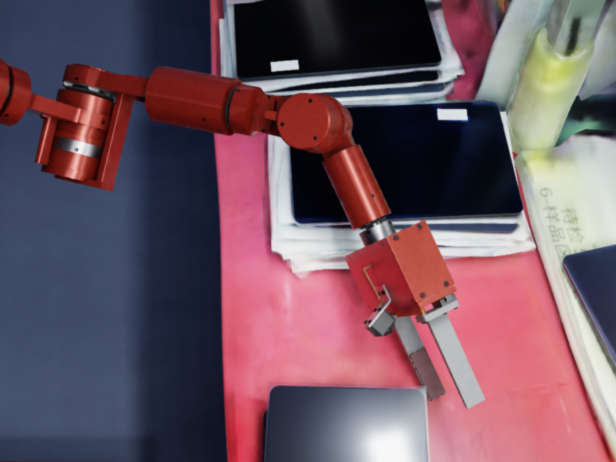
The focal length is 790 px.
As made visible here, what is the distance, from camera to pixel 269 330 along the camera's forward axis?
3.058 ft

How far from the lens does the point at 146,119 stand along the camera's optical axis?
6.819 feet

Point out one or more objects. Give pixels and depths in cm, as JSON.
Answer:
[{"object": "stack tablet", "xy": [388, 18], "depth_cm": 110.7}]

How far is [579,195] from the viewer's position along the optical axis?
3.276ft

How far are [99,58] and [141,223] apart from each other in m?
0.578

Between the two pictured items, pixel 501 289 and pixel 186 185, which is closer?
pixel 501 289

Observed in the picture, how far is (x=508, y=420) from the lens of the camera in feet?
2.860

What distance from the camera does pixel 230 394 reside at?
890 millimetres

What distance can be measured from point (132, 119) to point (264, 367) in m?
1.323

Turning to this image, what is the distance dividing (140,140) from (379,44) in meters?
1.107

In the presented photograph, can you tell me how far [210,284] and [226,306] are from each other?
0.876 meters

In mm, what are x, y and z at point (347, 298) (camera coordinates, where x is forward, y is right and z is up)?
(953, 47, -82)

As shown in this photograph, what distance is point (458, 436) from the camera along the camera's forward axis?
863 mm

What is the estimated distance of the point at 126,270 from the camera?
6.027 feet

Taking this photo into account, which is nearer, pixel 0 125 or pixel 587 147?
pixel 587 147

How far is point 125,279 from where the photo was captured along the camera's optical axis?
5.984ft

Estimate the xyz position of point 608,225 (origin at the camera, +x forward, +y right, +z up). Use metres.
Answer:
(0.974, 0.370, 0.007)

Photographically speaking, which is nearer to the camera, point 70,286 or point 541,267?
point 541,267
